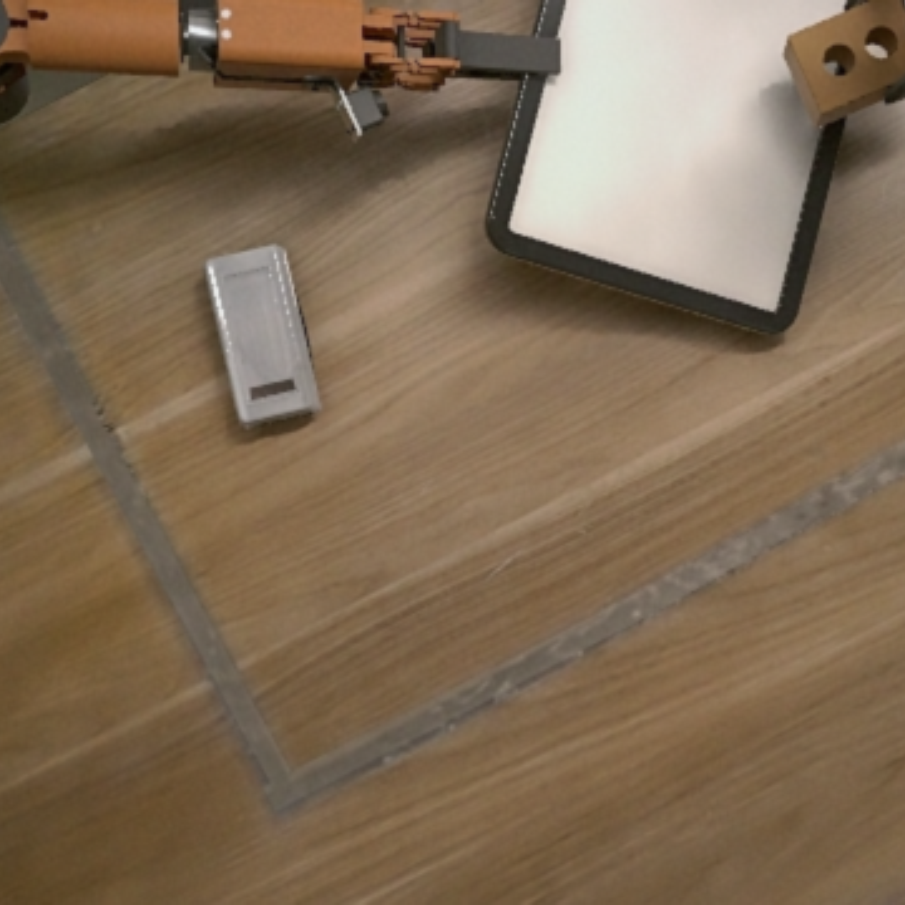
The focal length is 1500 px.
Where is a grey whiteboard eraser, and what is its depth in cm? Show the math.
Position in the image: (252, 368)
Endpoints: (244, 251), (282, 419)
Size in pixels = √((282 − 244)² + (419 − 251)²) = 172 px
Actual size ≈ 11.1 cm
Depth = focal length × actual size ÷ size in pixels = 1500 × 11.1 ÷ 172 = 96.8 cm
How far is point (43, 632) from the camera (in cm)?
98.1
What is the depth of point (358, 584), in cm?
98.8
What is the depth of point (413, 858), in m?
0.981
